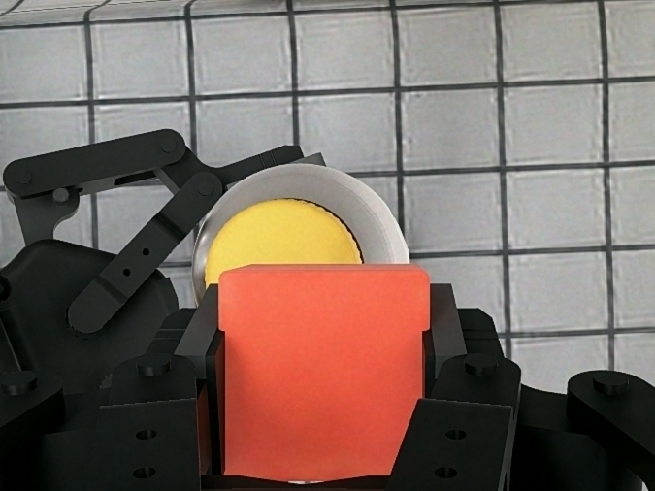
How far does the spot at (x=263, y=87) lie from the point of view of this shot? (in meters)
The camera is 0.464 meters from the spot at (x=263, y=87).
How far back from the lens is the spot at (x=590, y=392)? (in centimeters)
13.9 centimeters.
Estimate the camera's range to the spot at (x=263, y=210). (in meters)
That's 0.248 meters.
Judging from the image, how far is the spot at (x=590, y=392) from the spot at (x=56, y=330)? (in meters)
0.223 meters
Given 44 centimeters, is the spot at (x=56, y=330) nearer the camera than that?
Yes
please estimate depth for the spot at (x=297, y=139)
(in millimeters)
It's about 463 millimeters away.
